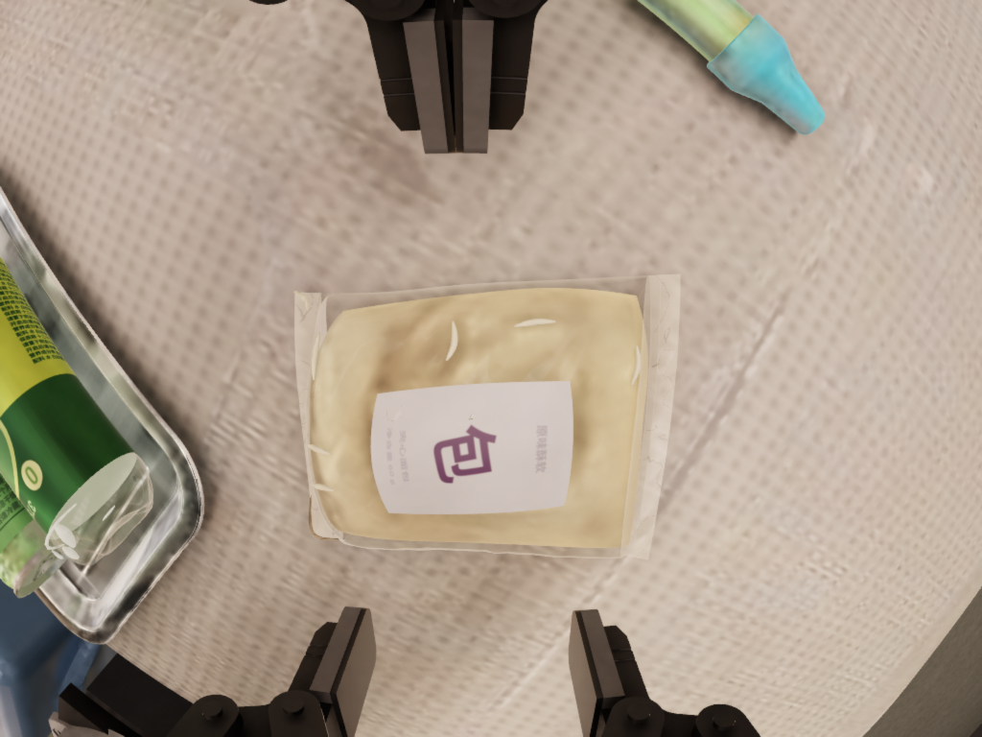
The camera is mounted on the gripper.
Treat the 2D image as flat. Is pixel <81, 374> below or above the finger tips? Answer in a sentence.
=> In the 2D image, pixel <81, 374> is above the finger tips.
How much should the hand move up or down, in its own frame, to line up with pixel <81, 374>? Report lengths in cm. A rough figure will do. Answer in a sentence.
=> The up/down move of the end effector in its own frame that lines it up with pixel <81, 374> is 6 centimeters up.
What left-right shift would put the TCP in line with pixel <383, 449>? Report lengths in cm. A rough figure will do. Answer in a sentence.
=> The sideways correction needed to align the end effector with pixel <383, 449> is 3 centimeters to the left.
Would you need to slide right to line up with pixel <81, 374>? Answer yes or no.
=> no
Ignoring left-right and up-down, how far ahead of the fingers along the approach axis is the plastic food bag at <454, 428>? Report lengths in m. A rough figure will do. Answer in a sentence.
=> The plastic food bag at <454, 428> lies ahead of the gripper tips, along the gripper axis, by 0.03 meters.
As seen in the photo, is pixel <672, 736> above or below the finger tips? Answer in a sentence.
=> In the photo, pixel <672, 736> is below the finger tips.
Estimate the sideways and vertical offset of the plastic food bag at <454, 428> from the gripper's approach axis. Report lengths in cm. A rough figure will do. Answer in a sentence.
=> To center the plastic food bag at <454, 428> on the tool axis, the gripper moves 1 centimeter to the left and 6 centimeters up.
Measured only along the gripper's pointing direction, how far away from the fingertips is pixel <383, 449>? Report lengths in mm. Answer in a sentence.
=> The forward distance from the fingertips along the gripper's pointing direction to pixel <383, 449> is 31 millimeters.
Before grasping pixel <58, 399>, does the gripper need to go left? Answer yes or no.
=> yes
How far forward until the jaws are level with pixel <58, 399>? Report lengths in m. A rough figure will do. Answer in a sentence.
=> Along the gripper's pointing direction, pixel <58, 399> lies ahead of the fingertips by 0.04 meters.
